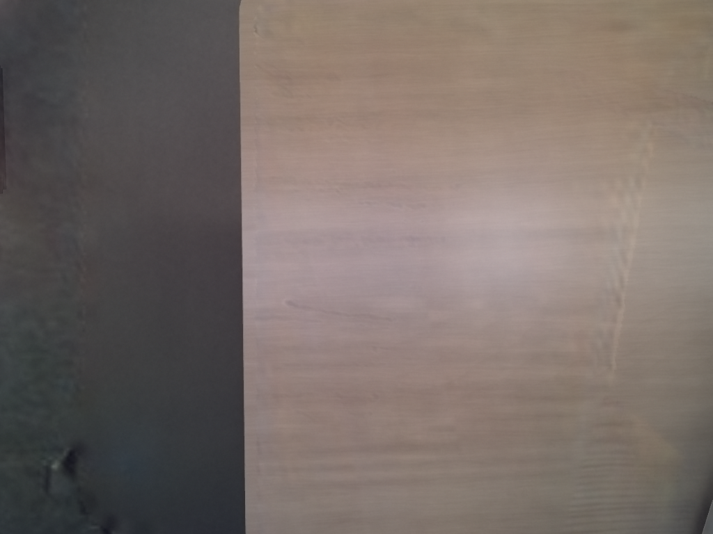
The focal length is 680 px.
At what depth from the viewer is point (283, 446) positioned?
37.5cm

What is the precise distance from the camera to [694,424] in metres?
0.381

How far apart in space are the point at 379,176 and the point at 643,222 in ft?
0.513

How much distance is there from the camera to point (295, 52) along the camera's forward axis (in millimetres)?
404

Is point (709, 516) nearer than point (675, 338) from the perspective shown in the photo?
Yes

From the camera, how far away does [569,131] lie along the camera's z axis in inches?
15.78

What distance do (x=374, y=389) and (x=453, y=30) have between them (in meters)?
0.219

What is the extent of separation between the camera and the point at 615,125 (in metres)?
0.402

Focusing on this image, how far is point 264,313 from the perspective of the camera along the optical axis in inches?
15.12

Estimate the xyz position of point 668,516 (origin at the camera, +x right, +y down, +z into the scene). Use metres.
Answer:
(0.173, 0.139, 0.375)

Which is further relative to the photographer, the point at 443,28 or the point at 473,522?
the point at 443,28

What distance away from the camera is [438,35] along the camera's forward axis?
1.334 feet

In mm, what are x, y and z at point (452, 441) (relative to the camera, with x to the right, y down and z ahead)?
(54, 97, 378)

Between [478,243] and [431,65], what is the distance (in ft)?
0.364

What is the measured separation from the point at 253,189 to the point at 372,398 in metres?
0.138

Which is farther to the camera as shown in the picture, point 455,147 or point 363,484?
point 455,147

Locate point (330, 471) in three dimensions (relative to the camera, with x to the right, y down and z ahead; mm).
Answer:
(-14, 113, 374)

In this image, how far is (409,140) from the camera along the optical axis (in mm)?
398

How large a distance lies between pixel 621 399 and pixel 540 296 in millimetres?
73

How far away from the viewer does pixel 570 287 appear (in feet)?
1.278

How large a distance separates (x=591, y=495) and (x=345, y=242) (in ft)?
0.647
